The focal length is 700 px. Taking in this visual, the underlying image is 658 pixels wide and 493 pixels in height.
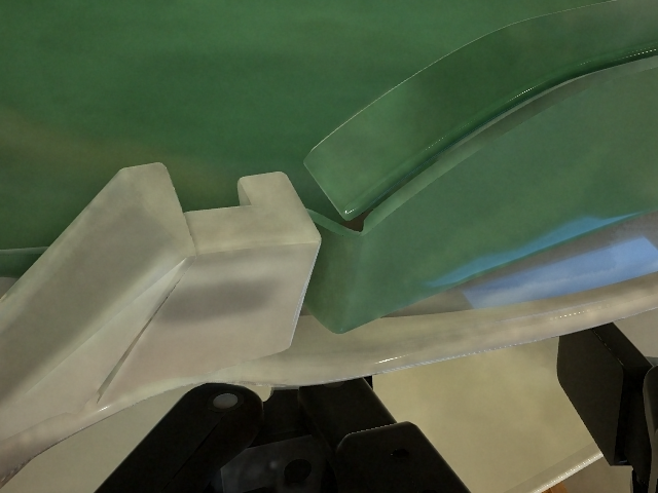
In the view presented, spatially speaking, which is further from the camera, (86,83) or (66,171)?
(86,83)

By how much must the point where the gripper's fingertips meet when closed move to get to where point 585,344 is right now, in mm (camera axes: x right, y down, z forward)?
(23, 0, -21)

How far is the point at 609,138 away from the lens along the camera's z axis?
0.069m

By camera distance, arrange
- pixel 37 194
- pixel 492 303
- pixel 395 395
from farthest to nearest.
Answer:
pixel 395 395 > pixel 492 303 > pixel 37 194

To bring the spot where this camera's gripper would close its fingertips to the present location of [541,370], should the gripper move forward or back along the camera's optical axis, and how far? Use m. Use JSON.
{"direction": "forward", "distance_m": 0.120}

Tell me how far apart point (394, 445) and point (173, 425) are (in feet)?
0.120

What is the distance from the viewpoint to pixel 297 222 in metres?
0.063

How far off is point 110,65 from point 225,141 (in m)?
0.037

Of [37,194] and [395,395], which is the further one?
[395,395]

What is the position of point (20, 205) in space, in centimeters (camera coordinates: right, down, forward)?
(-3.5, -0.5, 7.9)

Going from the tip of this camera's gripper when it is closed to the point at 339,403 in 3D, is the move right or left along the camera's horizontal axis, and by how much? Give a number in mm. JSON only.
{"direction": "left", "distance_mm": 30}

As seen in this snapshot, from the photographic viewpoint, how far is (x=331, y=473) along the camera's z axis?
12.3 centimetres

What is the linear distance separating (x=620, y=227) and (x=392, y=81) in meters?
0.059

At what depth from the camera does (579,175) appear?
70mm

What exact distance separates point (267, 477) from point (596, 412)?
7.1cm

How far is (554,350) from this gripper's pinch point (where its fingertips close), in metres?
0.139

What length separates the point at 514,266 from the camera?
9.8 centimetres

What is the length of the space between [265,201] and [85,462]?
204mm

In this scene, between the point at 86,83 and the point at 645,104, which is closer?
the point at 645,104

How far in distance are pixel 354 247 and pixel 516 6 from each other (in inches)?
5.94

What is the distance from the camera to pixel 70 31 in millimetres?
134

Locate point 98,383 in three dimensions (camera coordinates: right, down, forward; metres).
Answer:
(-0.020, 0.012, 0.062)

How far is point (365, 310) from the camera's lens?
0.228 feet

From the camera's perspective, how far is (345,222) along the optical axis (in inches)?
3.11

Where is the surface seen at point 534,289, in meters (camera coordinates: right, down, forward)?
(0.031, 0.006, 0.105)

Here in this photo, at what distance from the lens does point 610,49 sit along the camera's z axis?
0.066 metres

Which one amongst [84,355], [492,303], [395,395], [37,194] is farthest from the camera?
[395,395]
